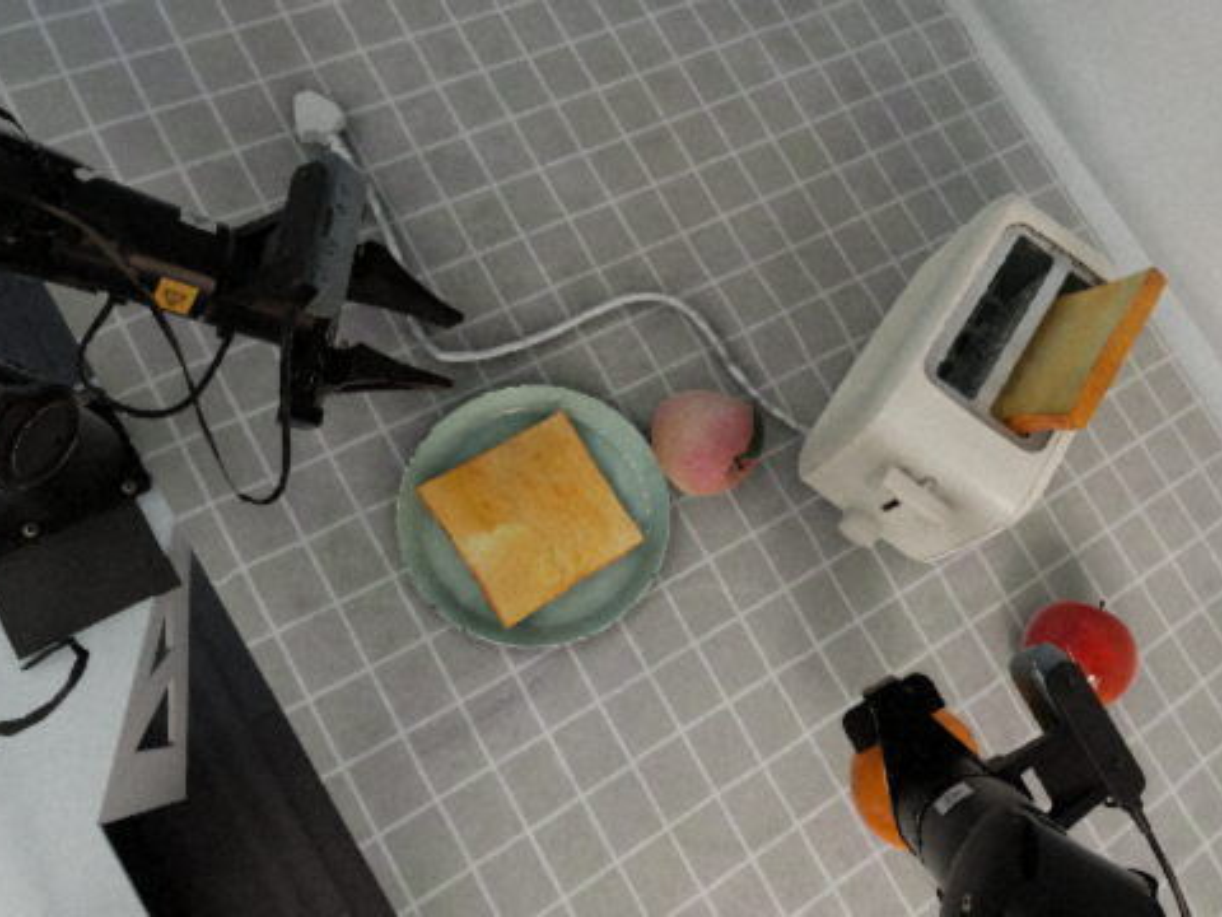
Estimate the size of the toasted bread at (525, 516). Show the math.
Actual span ~ 10.8 cm
Opposite edges: (463, 557), (597, 471)
Span in pixels = sqrt((597 - 463)**2 + (557 - 471)**2) = 159 px
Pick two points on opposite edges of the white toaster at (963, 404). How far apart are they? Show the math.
Actual span ~ 25.2 cm
Opposite edges: (868, 547), (1075, 237)
Span in pixels = sqrt((1075 - 868)**2 + (547 - 237)**2) = 373 px
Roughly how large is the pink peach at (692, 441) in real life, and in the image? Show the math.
Actual span ~ 8.0 cm
Opposite edges: (652, 441), (765, 441)
Span in pixels = 765 - 652 = 113 px
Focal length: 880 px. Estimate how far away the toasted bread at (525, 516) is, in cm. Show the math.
Distance from the camera = focal length * actual span / span in pixels = 880 * 10.8 / 159 = 59.8 cm
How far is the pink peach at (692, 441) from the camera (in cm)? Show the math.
Distance from the camera = focal length * actual span / span in pixels = 880 * 8.0 / 113 = 62.3 cm
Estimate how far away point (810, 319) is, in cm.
71.9
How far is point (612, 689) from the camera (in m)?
0.61
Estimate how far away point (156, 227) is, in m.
0.45
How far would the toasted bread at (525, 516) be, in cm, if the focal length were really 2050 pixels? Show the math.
Distance from the camera = focal length * actual span / span in pixels = 2050 * 10.8 / 159 = 139.2 cm
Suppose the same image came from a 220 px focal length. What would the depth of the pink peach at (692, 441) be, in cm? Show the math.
Distance from the camera = focal length * actual span / span in pixels = 220 * 8.0 / 113 = 15.6 cm
